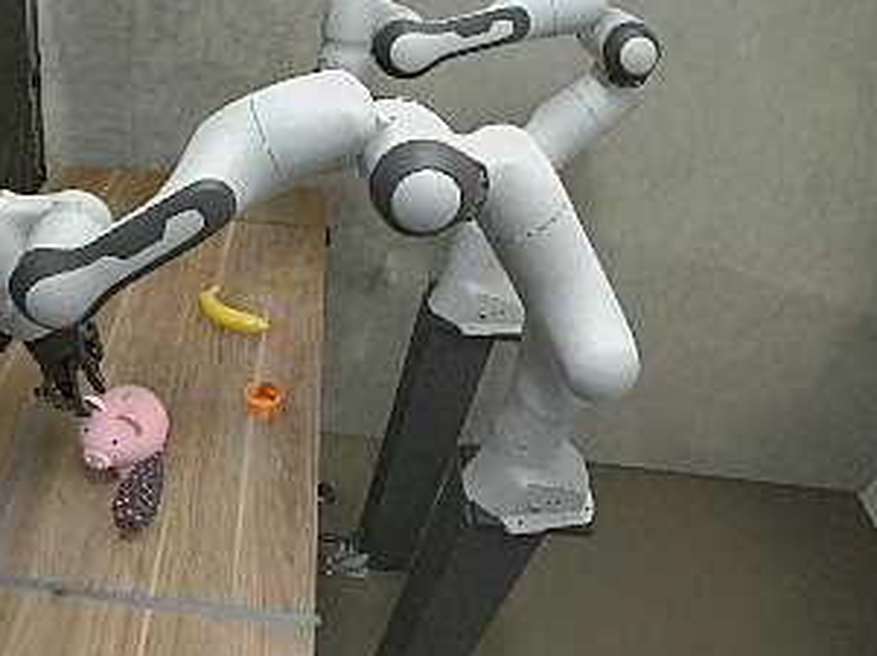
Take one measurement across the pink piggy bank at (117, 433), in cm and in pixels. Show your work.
Real size ≈ 13.0 cm
Edges: (79, 446), (165, 419)
Apparent size = √((165 − 79)² + (446 − 419)²) = 90 px
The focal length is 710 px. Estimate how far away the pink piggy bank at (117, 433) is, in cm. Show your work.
Distance from the camera = focal length × real size ÷ apparent size = 710 × 13.0 ÷ 90 = 102.6 cm
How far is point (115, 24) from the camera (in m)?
1.483
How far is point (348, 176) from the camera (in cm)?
178.1
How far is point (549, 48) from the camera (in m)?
1.520
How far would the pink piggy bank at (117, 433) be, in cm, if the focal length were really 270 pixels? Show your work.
Distance from the camera = focal length × real size ÷ apparent size = 270 × 13.0 ÷ 90 = 39.0 cm
